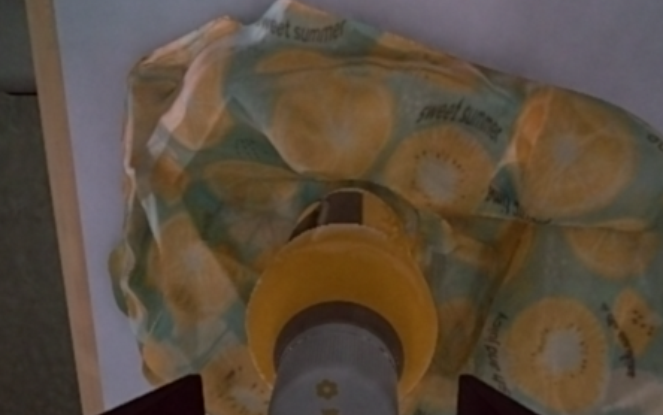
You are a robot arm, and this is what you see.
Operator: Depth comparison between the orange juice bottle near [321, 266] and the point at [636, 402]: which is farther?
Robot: The point at [636, 402] sits farther back.
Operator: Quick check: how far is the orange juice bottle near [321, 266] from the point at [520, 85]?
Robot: My estimate is 12.1 cm.
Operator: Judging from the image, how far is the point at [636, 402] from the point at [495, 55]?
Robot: Around 16.8 cm.
